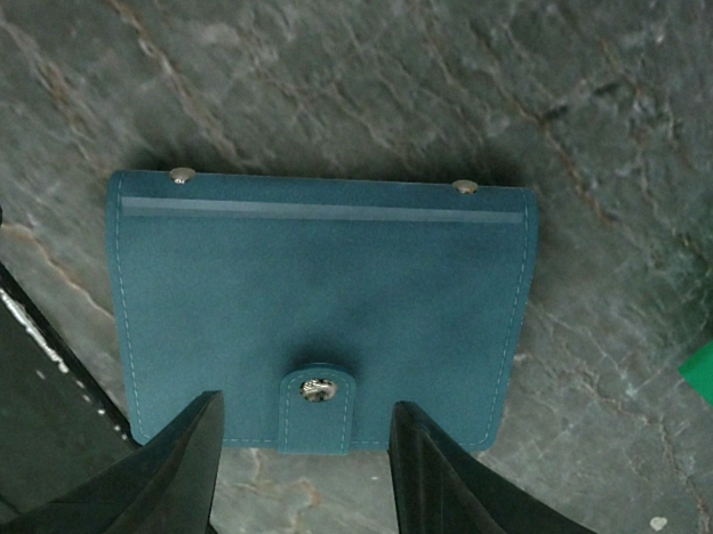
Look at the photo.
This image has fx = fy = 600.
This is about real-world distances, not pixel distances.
From pixel (239, 526) to pixel (627, 276) it is 15.8 centimetres.
From pixel (208, 500) to pixel (15, 283) it is 9.2 centimetres.
The depth of pixel (15, 283) is 17.2 centimetres.
The camera is separated from pixel (239, 526) by 21.5 centimetres.
Pixel (42, 202) lies at a distance from pixel (637, 155) of about 15.9 centimetres.
